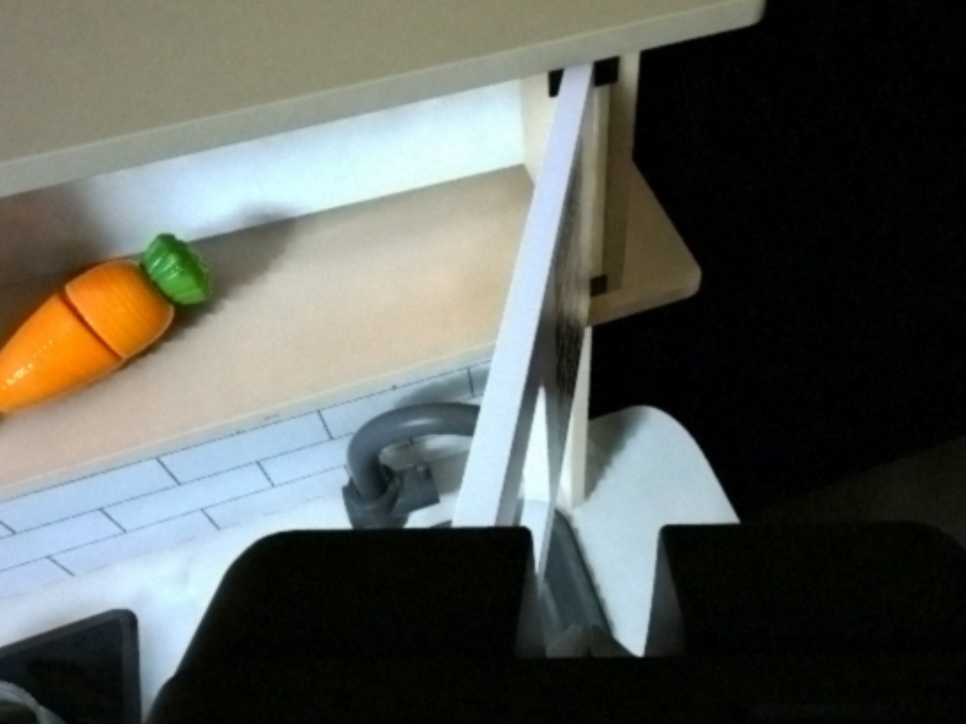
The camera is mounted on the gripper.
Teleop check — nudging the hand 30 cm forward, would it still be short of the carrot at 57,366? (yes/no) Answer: No
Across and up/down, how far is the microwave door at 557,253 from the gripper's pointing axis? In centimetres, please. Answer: Left by 0.6 cm and up by 4.9 cm
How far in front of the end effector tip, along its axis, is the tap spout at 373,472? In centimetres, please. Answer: Roughly 28.7 cm
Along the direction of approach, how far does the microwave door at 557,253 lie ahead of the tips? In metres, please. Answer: Roughly 0.082 m
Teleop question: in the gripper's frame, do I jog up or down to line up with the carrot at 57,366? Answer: Down
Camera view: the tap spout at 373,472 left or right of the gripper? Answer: Left
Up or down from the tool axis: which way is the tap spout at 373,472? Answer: Down
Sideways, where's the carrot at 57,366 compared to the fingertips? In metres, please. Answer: Left by 0.197 m
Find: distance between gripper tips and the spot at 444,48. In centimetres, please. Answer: Roughly 16.7 cm
